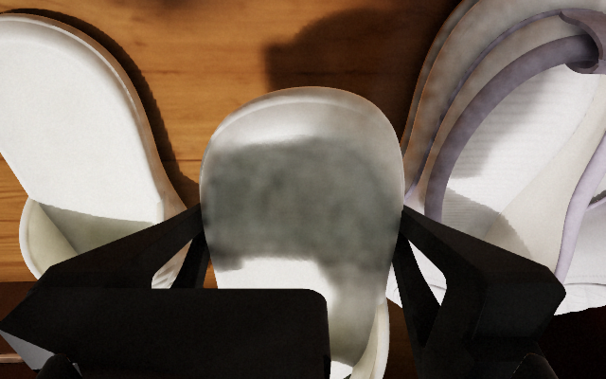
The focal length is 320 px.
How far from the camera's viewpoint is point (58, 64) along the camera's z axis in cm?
16.1

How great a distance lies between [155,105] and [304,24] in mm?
104

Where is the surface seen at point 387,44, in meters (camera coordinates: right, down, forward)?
(0.047, -0.081, 0.180)

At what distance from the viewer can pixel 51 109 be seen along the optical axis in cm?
17.7

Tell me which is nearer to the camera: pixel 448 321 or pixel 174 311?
pixel 174 311

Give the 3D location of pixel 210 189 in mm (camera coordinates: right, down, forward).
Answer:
(-34, 0, 121)

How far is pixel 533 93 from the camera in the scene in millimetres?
160

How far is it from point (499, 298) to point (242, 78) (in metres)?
0.168

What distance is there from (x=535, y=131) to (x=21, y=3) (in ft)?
0.887

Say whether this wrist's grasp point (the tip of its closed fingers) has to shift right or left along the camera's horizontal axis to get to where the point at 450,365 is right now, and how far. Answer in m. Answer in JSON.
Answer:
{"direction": "right", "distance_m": 0.045}

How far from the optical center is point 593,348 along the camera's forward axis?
37.5 centimetres

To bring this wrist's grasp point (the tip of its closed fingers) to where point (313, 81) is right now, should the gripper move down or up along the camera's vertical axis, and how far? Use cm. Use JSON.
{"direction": "up", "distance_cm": 7.5}

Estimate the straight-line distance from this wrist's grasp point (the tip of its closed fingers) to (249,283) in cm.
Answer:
4.7

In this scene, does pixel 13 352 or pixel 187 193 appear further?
pixel 13 352

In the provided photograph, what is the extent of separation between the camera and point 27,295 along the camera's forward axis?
0.076m

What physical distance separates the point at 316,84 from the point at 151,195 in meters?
0.133

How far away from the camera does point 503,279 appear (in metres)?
0.076

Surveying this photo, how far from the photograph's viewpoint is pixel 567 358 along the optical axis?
40.9 centimetres

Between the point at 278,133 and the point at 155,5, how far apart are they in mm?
116

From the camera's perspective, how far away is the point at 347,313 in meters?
0.188

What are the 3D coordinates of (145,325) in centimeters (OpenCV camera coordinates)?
(-3.4, 2.9, 6.9)

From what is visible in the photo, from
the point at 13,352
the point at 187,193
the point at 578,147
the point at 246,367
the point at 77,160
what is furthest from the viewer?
the point at 13,352

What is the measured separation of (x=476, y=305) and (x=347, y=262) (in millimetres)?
73

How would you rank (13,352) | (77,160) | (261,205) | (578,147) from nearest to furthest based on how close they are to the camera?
1. (261,205)
2. (578,147)
3. (77,160)
4. (13,352)

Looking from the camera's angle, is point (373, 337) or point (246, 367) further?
point (373, 337)

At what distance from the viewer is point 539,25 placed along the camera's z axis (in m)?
0.132

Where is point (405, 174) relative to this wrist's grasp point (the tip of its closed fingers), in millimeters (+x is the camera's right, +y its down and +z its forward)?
(68, -20, 54)
